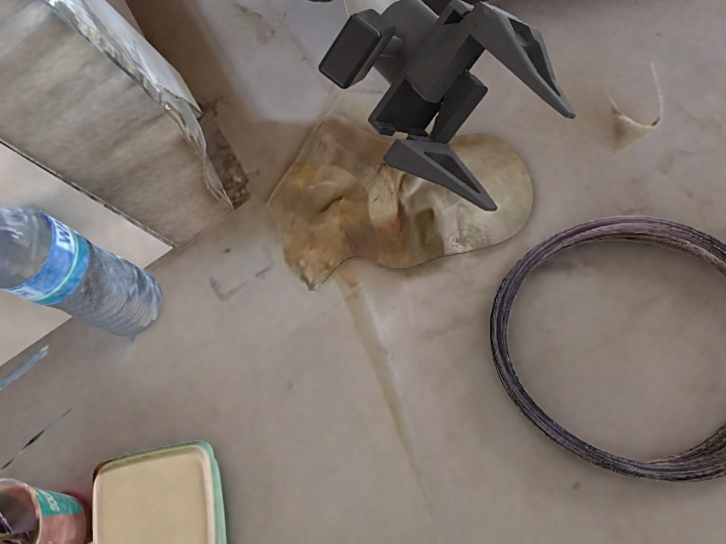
Q: depth of point (x=33, y=516)
A: Roughly 985 mm
Q: How much is the distance from the clear water bottle at (x=125, y=306) to point (x=33, y=516)?
A: Roughly 291 mm
Q: Determine whether the cream lid at (x=175, y=495) is positioned at a distance of less than 400 mm from the camera. Answer yes or no.
A: No
